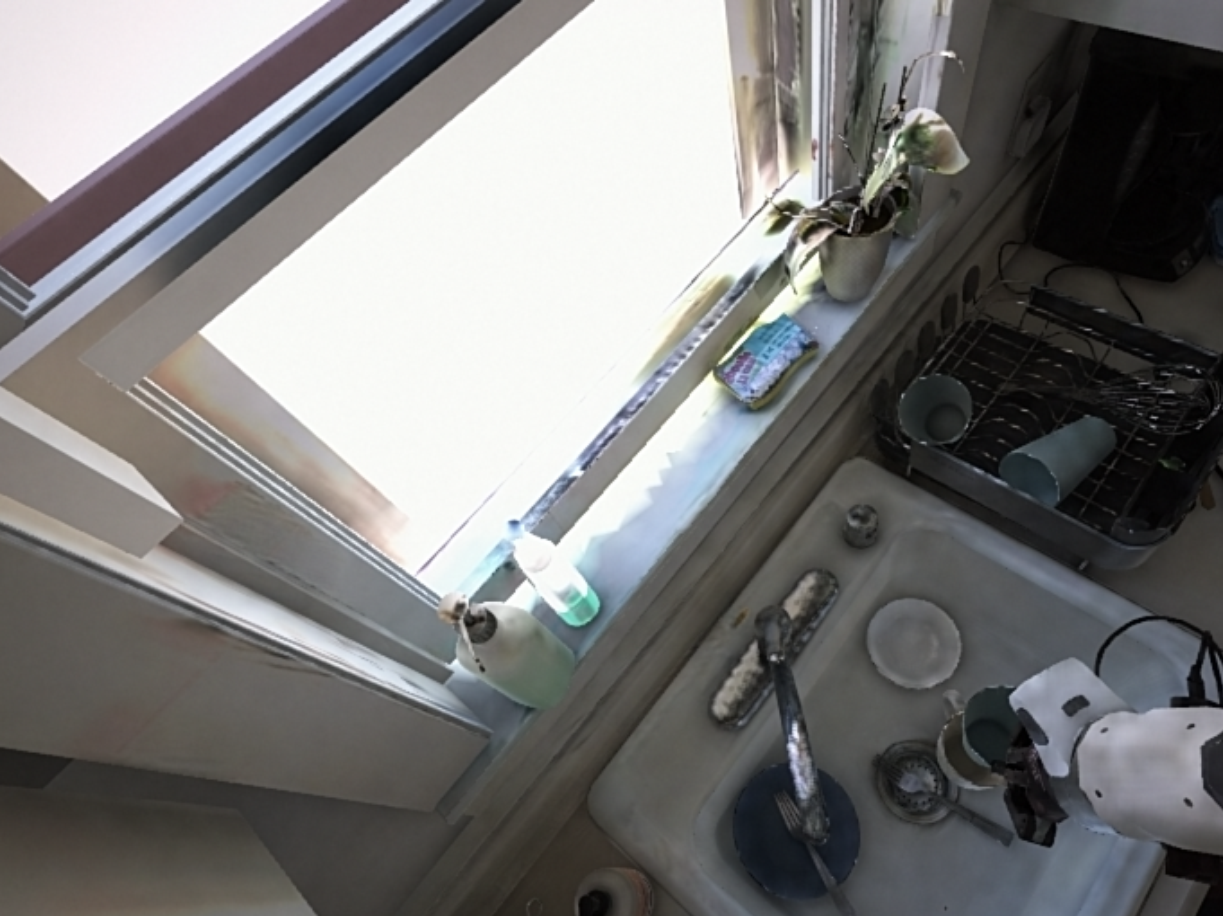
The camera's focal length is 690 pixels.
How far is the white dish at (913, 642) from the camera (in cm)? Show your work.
Physical size ≈ 13.8 cm
Edge pixels: (882, 675), (945, 612)
Apparent size = √((945 - 882)² + (675 - 612)²) = 89 px
Distance = focal length × physical size / apparent size = 690 × 13.8 / 89 = 107.0 cm
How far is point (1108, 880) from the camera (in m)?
0.742
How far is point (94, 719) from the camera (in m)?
0.328
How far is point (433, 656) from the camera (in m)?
0.691
